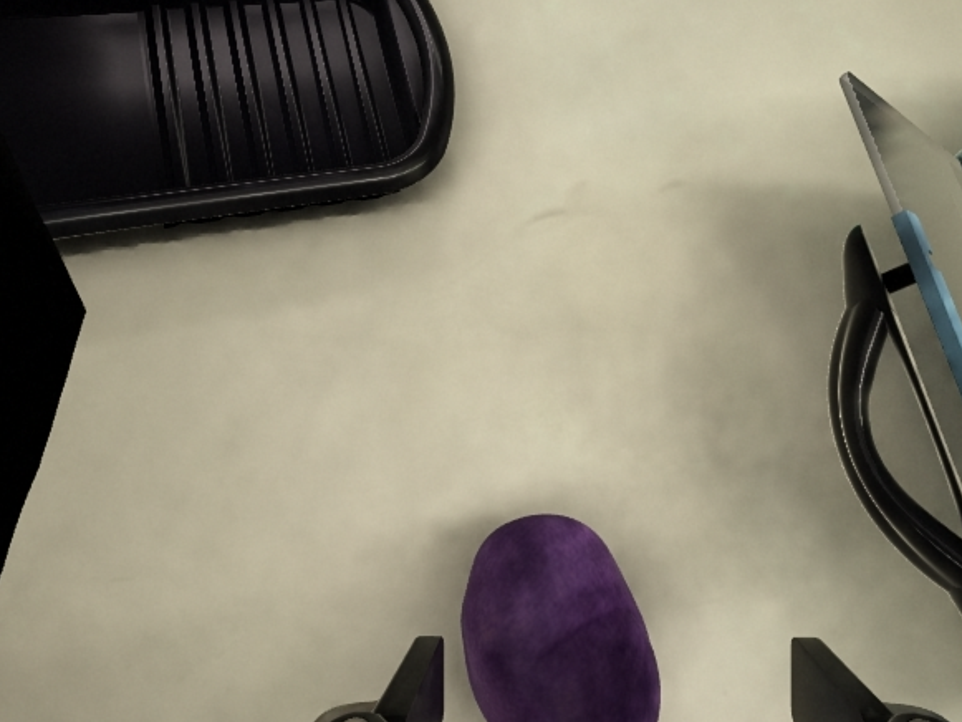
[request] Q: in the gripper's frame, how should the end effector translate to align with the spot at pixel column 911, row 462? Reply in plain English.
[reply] Adjust 15.4 cm to the right and 3.1 cm up.
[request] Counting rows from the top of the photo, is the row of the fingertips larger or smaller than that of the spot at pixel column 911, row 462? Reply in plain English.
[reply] The row number is larger for the fingertips.
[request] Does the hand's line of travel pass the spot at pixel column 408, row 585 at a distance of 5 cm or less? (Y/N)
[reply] N.
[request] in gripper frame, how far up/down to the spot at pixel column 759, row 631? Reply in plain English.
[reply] The gripper's vertical error to the spot at pixel column 759, row 631, expressed in its own frame, is 3.4 cm down.
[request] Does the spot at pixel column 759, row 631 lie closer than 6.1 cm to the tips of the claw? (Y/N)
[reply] N.
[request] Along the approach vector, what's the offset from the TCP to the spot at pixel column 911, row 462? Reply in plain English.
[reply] Something like 12.8 cm.
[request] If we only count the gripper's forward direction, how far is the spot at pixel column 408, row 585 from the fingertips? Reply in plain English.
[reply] Something like 7.4 cm.
